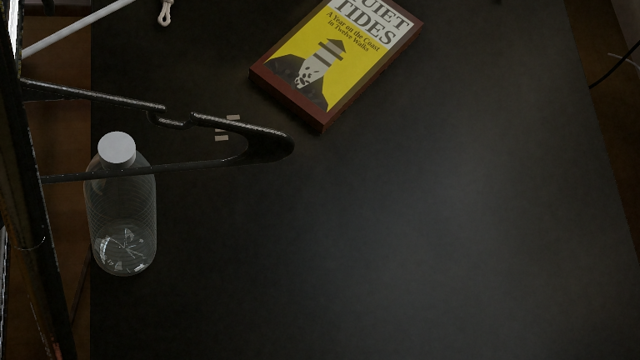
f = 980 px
Q: Need to know if the black hanger @ (260, 150) is further from the camera than the point at (63, 83).
[A] No
[B] Yes
A: A
Q: Of the point at (47, 222) and the point at (560, 327), which has the smaller depth?
[A] the point at (560, 327)
[B] the point at (47, 222)
A: B
Q: How far from the point at (483, 42) is the point at (30, 12)?
[A] 395 mm
[B] 740 mm
[C] 1386 mm
[D] 2596 mm
A: B
Q: Is the point at (205, 98) at a shallower depth than the point at (30, 12)?
[A] No
[B] Yes
A: B
